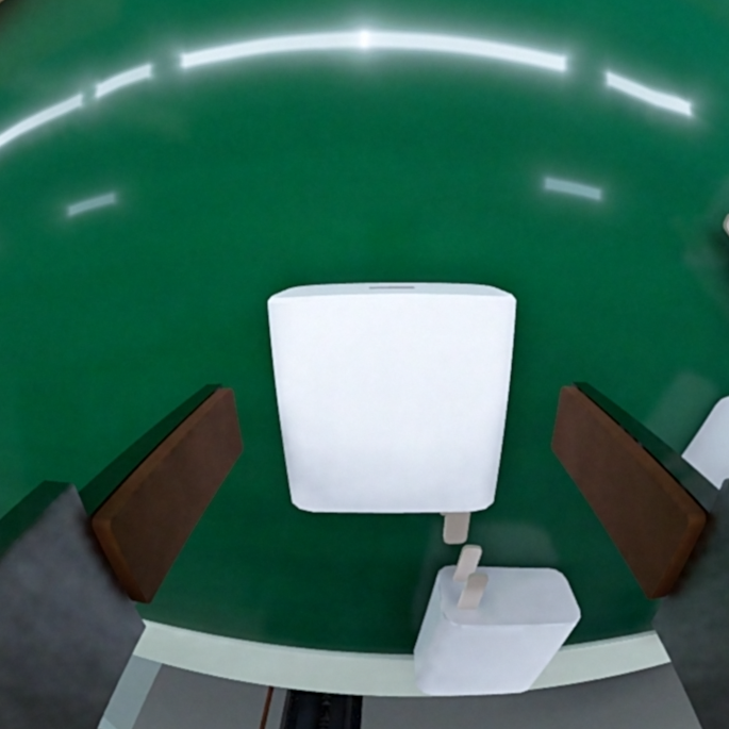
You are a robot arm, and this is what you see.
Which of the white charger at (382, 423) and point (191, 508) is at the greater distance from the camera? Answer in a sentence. Looking at the white charger at (382, 423) and point (191, 508), the one further back is the white charger at (382, 423).
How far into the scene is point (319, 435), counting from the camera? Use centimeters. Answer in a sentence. In this image, the depth of point (319, 435) is roughly 8.3 cm.
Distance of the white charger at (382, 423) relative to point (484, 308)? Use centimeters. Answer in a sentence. Measured in 3D, the distance from point (484, 308) to the white charger at (382, 423) is 3.1 cm.
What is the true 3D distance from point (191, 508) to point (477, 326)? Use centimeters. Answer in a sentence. The distance separating point (191, 508) and point (477, 326) is roughly 6.1 cm.
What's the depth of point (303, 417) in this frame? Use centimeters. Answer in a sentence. As far as I can tell, point (303, 417) is 8.2 cm from the camera.
